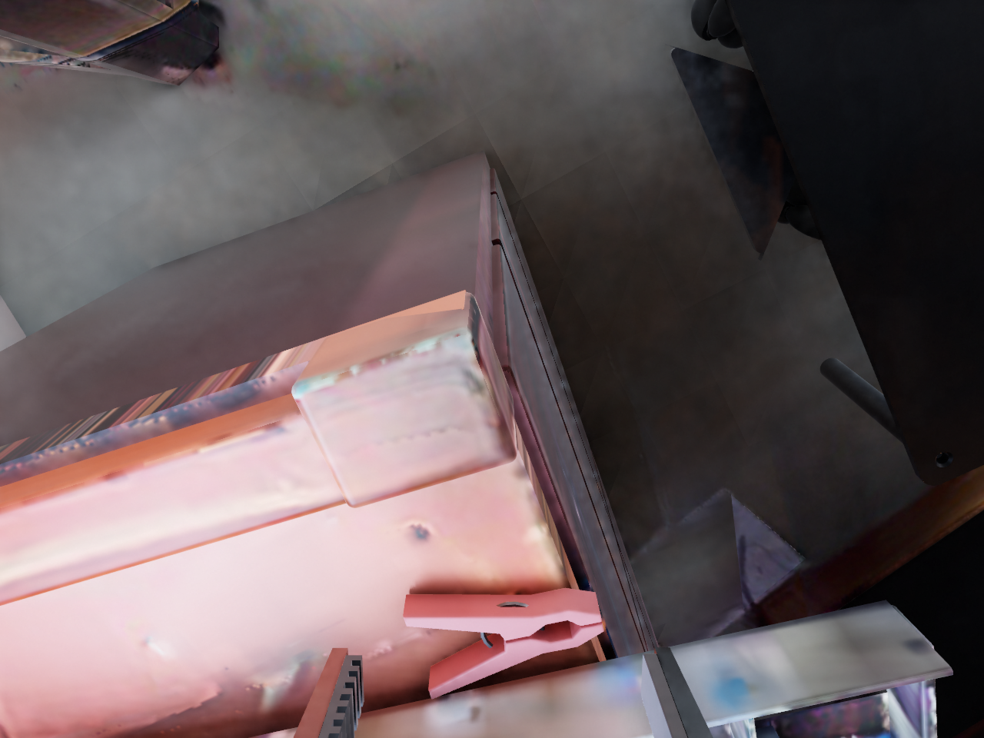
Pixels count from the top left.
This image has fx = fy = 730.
Quick one: fingertip distance to the pink clothes peg? Say it as you would aloud.
thirty-three millimetres
Quick one: fingertip distance to the surface at (207, 341)? Say it as you would aloud.
two hundred seven millimetres
Quick one: fingertip distance to the surface at (334, 314)? Say it as you would aloud.
one hundred fifty-six millimetres
Quick one: fingertip distance to the surface at (915, 258)? Say it as you would aloud.
four hundred twenty-eight millimetres
